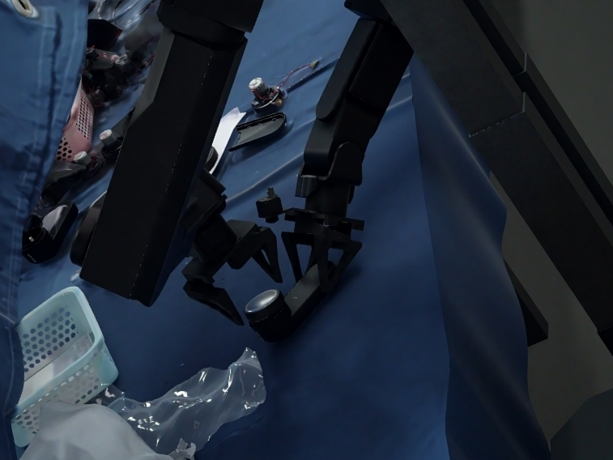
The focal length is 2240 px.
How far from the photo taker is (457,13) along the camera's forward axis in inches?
101.21

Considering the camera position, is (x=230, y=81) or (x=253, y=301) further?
(x=253, y=301)

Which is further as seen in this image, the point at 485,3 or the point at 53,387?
the point at 53,387

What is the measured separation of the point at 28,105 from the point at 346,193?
3.211 ft

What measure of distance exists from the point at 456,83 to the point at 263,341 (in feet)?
1.690

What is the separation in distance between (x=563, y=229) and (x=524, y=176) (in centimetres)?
8.9

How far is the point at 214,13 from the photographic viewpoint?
2390 millimetres

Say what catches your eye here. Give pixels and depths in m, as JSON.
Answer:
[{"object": "black plastic component", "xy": [260, 129], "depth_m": 3.490}, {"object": "light blue plastic basket", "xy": [77, 296], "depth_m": 3.245}, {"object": "clear plastic bag", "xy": [208, 398], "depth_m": 2.914}]

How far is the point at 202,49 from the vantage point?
2.409m

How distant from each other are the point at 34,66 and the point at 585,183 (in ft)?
4.526

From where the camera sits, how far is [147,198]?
8.169 ft

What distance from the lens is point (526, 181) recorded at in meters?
2.688

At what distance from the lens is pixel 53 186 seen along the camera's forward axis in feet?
12.144

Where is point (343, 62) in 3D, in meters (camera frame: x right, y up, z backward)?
(0.050, 0.223, -2.991)

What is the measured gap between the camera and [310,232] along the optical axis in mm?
2961

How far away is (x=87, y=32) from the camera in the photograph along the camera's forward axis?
4.021m

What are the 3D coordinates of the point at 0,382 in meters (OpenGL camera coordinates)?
(-0.430, -0.214, -3.149)

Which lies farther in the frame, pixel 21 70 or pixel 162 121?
pixel 21 70
